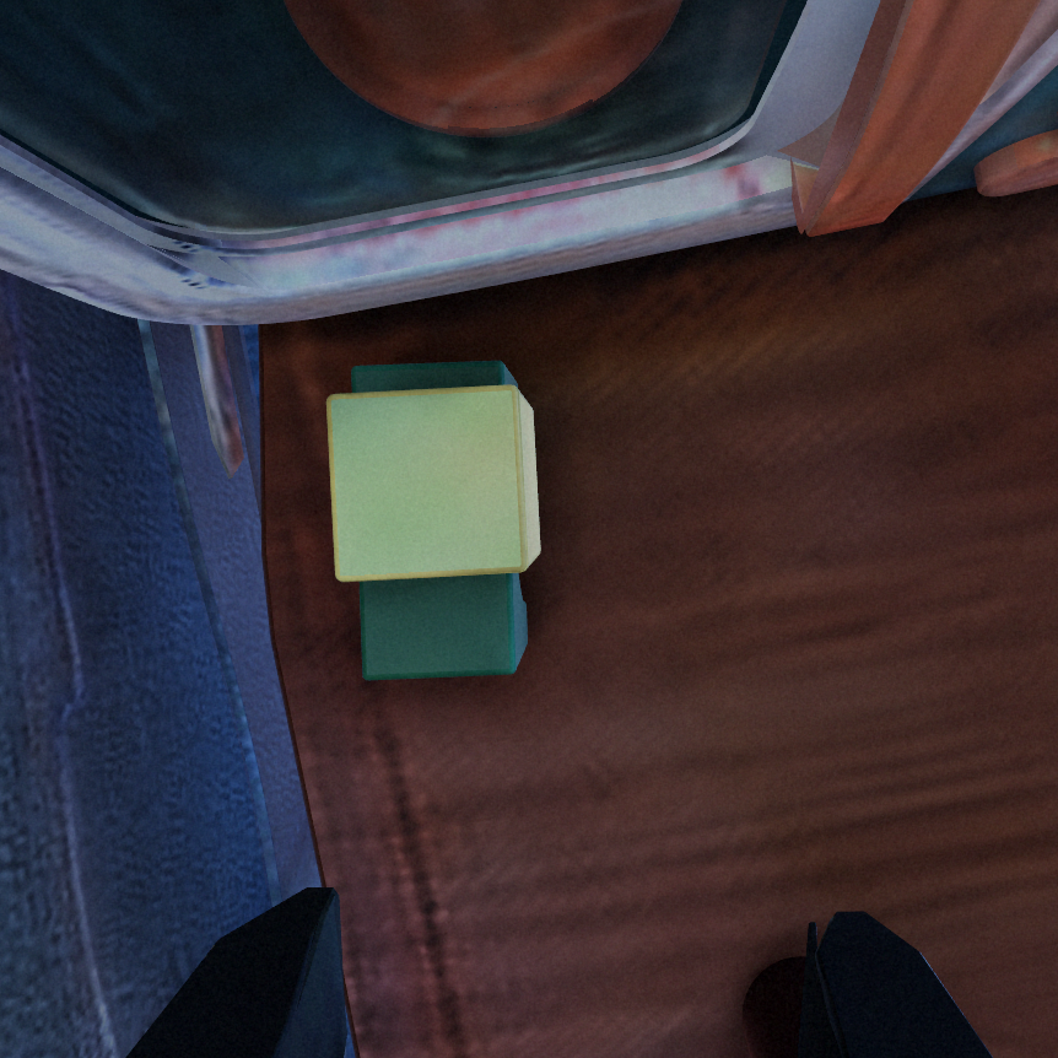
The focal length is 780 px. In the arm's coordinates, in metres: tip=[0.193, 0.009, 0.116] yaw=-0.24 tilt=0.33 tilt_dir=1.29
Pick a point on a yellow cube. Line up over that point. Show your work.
Yellow cube: at (395, 495)
Going straight down, the gripper lands at: (585, 741)
Gap right in the image ≈ -0.027 m
Gap up in the image ≈ 0.057 m
Image right, in the arm's axes = (cos(yaw), sin(yaw)) = (cos(-0.24), sin(-0.24)) = (0.971, -0.238)
Image up, in the arm's axes = (-sin(yaw), cos(yaw)) = (0.238, 0.971)
Move = gap right * image right + gap up * image up = -0.027 * (0.971, -0.238) + 0.057 * (0.238, 0.971) = (-0.013, 0.062) m
New position = tip + move = (0.193, 0.009) + (-0.013, 0.062) = (0.180, 0.071) m
Length of the move = sqrt((-0.013)^2 + 0.062^2) = 0.063 m
Lined up to begin with (within 0.02 m)? 0.063 >= 0.02, so no
